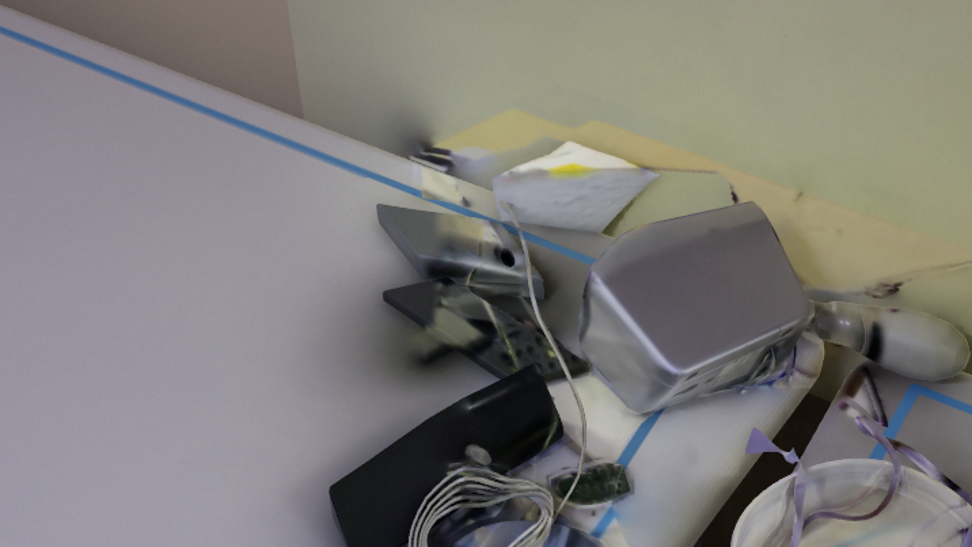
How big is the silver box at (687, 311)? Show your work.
True size ≈ 16.0 cm
Edges: (578, 335), (802, 287)
Apparent size = √((802 - 578)² + (335 - 287)²) = 229 px
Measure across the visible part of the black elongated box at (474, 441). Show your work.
True size ≈ 17.9 cm
Edges: (339, 533), (549, 391)
Apparent size = √((549 - 339)² + (533 - 391)²) = 254 px
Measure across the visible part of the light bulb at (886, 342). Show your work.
True size ≈ 4.4 cm
Edges: (881, 365), (895, 306)
Apparent size = √((895 - 881)² + (365 - 306)²) = 61 px
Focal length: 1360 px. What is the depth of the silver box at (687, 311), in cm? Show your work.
Depth = focal length · true size / apparent size = 1360 · 16.0 / 229 = 95.0 cm
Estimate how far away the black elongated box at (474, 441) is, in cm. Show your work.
Depth = focal length · true size / apparent size = 1360 · 17.9 / 254 = 95.8 cm
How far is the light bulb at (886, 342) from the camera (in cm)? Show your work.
Depth = focal length · true size / apparent size = 1360 · 4.4 / 61 = 98.1 cm
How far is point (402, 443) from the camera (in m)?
0.928
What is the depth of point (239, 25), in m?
1.251
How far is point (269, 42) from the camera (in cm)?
124.3
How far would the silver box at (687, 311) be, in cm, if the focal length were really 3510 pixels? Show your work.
Depth = focal length · true size / apparent size = 3510 · 16.0 / 229 = 245.2 cm
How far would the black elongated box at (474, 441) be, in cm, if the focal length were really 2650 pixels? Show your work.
Depth = focal length · true size / apparent size = 2650 · 17.9 / 254 = 186.8 cm
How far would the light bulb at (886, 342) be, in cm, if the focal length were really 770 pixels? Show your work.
Depth = focal length · true size / apparent size = 770 · 4.4 / 61 = 55.5 cm
